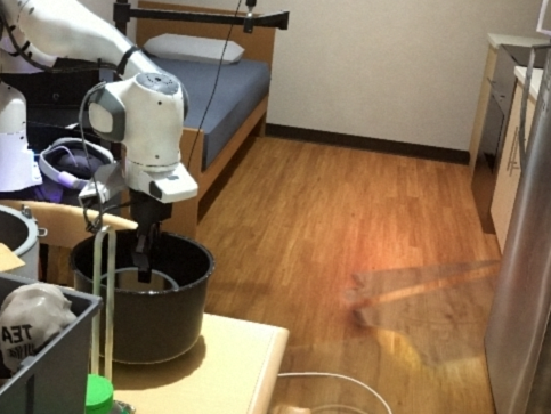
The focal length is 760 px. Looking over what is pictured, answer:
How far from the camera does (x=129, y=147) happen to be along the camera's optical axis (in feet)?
3.890

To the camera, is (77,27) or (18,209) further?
(18,209)

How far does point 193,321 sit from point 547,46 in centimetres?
169.2

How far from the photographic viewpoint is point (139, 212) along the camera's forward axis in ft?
3.982

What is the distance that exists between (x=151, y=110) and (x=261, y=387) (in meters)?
0.463

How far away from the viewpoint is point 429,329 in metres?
3.042

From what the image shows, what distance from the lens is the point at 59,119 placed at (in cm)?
227.1

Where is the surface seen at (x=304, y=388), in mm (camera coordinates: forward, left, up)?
(2567, -92, -601)

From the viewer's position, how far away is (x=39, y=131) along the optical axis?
2195 millimetres

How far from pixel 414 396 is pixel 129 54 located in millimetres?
1732

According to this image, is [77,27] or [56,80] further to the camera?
[56,80]

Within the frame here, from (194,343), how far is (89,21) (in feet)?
1.928

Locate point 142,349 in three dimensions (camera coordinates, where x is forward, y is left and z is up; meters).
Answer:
(1.178, 0.208, -0.221)

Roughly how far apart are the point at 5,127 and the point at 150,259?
71.7 centimetres

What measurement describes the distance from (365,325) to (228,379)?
73.19 inches

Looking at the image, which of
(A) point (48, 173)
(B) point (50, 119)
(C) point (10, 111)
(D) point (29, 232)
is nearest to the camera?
(D) point (29, 232)

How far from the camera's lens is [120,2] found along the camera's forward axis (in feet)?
6.722

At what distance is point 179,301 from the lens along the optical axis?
3.842 ft

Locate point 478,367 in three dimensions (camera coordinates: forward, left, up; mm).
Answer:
(2820, -728, -577)

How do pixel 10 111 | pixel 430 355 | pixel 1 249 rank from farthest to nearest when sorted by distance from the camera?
pixel 430 355
pixel 10 111
pixel 1 249

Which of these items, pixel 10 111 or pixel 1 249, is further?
pixel 10 111

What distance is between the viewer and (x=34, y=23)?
126.7 cm

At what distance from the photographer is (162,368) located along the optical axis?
1210 millimetres
